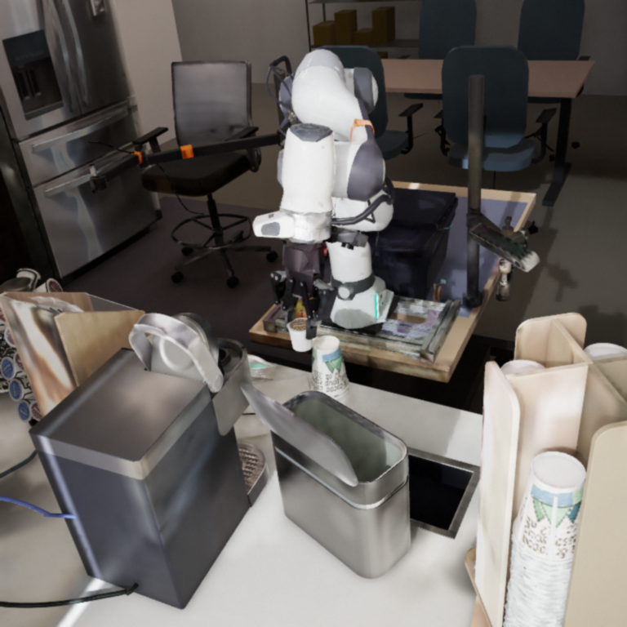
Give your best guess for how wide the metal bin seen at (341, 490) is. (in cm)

34.2 centimeters

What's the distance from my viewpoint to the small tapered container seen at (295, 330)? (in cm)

117.2 centimeters

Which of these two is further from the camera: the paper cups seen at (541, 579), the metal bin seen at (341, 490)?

the metal bin

